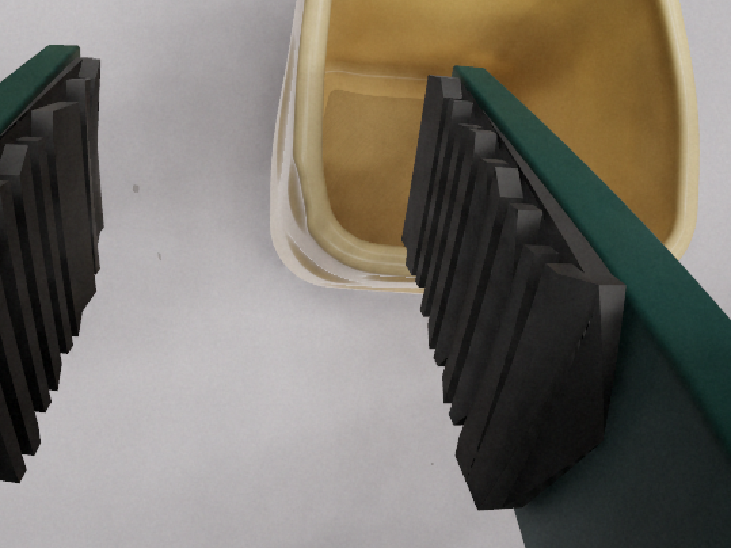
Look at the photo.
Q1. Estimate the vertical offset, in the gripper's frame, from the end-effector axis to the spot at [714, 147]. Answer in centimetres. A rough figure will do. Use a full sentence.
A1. The gripper's vertical error to the spot at [714, 147], expressed in its own frame, is 6 cm down.

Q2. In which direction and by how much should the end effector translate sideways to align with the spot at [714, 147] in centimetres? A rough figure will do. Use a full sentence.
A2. The sideways correction needed to align the end effector with the spot at [714, 147] is 18 cm to the right.

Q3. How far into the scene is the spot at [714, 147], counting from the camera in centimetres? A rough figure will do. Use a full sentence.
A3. The spot at [714, 147] has a depth from the camera of 23 cm.

